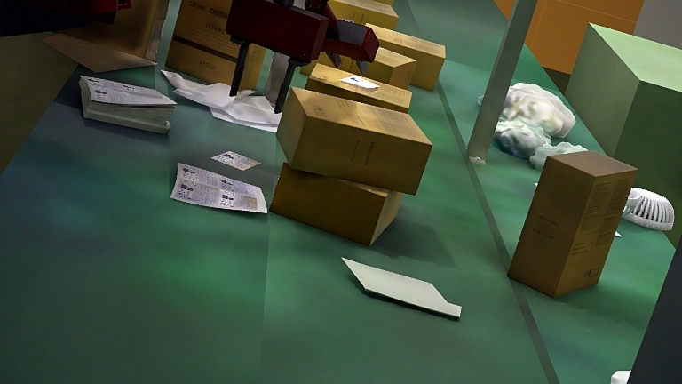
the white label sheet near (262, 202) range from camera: 242 cm
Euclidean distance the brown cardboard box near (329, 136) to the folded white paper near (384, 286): 29 cm
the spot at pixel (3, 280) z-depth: 184 cm
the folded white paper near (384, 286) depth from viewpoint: 219 cm
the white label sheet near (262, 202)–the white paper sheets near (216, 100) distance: 58 cm
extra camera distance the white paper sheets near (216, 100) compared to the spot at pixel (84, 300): 110 cm
